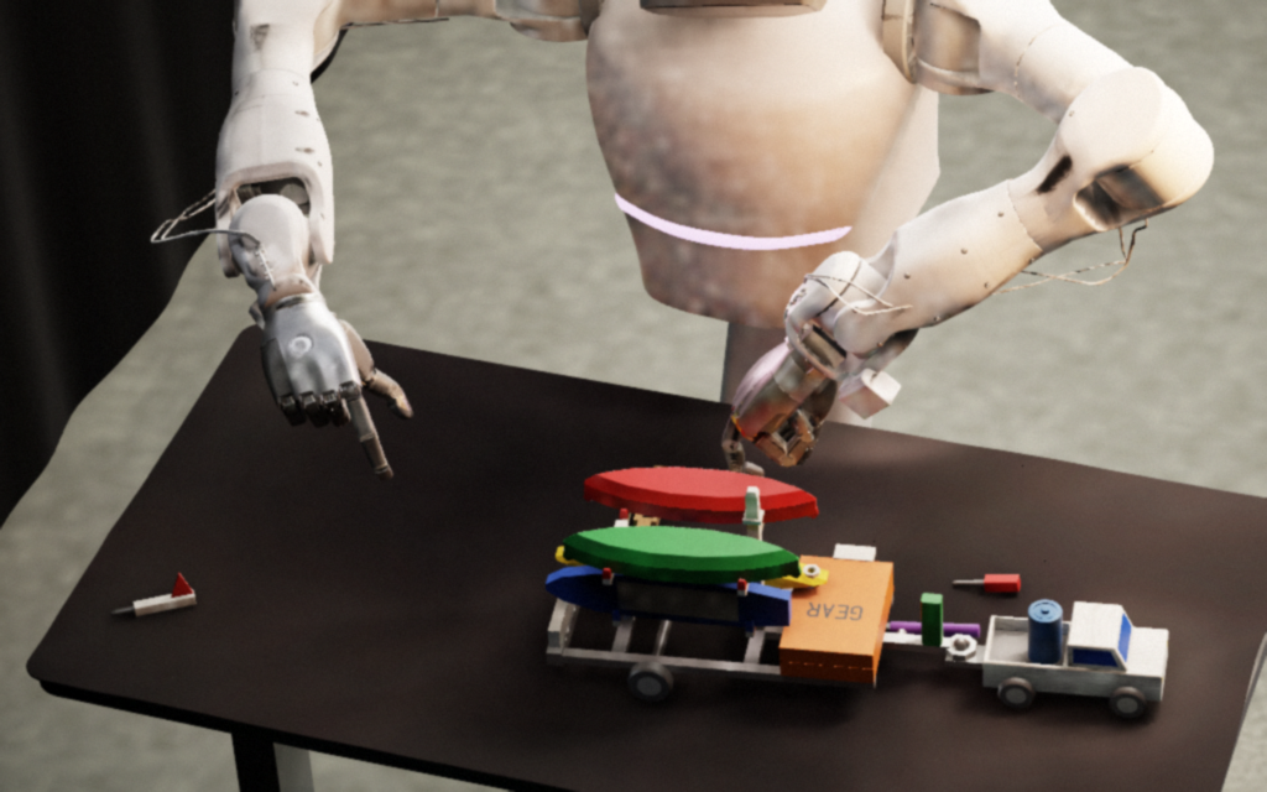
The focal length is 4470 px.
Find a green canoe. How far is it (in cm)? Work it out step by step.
Location: (752, 562)
Edge pixels: (564, 546), (799, 564)
Size in pixels = √((799 - 564)² + (564 - 546)²) = 236 px
True size ≈ 22.9 cm
Distance from the camera = focal length · true size / size in pixels = 4470 · 22.9 / 236 = 433.7 cm
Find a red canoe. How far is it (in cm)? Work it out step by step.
Location: (682, 491)
Edge pixels: (584, 487), (816, 504)
Size in pixels = √((816 - 584)² + (504 - 487)²) = 233 px
True size ≈ 23.0 cm
Distance from the camera = focal length · true size / size in pixels = 4470 · 23.0 / 233 = 441.2 cm
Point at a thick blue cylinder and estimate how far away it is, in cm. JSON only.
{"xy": [1051, 615], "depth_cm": 432.3}
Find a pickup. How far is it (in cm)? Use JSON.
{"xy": [1121, 654], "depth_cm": 431.2}
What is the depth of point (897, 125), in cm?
449.2
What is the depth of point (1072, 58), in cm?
431.1
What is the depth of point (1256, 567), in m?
4.499
